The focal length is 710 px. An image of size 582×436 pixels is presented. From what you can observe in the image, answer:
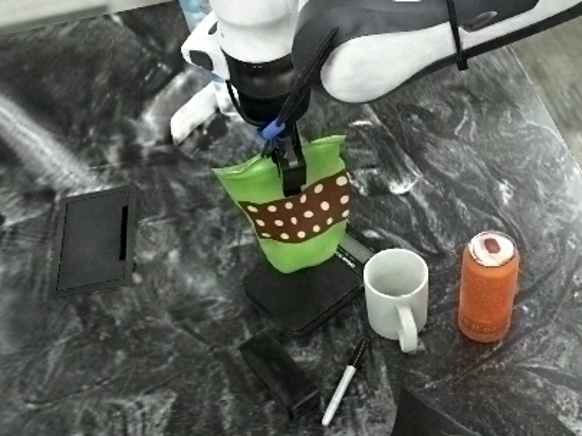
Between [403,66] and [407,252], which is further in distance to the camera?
[407,252]

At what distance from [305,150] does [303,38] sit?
10.61 inches

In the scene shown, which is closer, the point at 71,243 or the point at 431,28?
the point at 431,28

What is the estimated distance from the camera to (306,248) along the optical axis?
919 millimetres

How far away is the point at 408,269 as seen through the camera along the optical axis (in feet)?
3.101

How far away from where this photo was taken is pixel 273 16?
2.060 ft

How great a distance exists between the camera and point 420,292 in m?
0.883

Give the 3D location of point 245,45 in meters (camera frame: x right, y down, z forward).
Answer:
(-0.042, -0.157, 0.657)

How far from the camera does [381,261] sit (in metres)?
0.936

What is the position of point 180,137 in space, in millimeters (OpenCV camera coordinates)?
(-200, -145, 1290)

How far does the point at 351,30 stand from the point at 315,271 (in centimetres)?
51.4

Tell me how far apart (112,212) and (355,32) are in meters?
0.750

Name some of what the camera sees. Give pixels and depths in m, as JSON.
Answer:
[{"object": "dark grey eraser", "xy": [298, 394], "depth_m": 0.873}, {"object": "white mug", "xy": [404, 287], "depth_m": 0.976}, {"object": "green snack bag", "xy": [303, 229], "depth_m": 0.905}, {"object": "orange can", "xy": [493, 268], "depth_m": 0.815}]

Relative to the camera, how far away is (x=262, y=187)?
33.31 inches

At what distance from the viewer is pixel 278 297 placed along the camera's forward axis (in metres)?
0.986

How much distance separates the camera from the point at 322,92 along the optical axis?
58.7 centimetres

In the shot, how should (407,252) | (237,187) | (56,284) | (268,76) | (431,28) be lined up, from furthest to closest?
1. (56,284)
2. (407,252)
3. (237,187)
4. (268,76)
5. (431,28)

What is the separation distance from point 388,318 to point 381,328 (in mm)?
32
